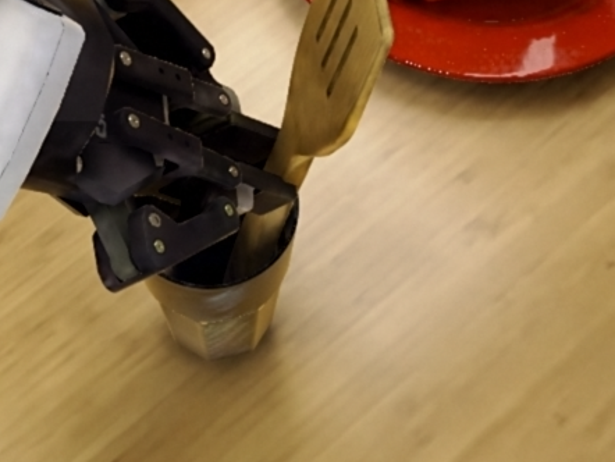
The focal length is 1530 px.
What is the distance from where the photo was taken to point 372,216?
803 mm

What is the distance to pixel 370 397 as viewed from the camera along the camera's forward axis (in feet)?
2.51

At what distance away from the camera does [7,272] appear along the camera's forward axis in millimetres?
787

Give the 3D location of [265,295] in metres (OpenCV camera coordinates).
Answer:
(-0.019, 0.029, 0.684)

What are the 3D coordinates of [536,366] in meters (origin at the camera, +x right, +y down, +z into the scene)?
(0.115, 0.068, 0.772)

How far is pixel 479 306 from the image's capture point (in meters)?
0.78

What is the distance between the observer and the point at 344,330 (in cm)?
77.8

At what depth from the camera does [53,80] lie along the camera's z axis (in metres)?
0.43

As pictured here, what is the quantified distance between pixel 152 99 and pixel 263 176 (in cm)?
6.3

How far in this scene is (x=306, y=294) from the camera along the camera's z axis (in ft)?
2.58

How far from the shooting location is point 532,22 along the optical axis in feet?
2.76

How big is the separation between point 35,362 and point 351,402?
15.8cm
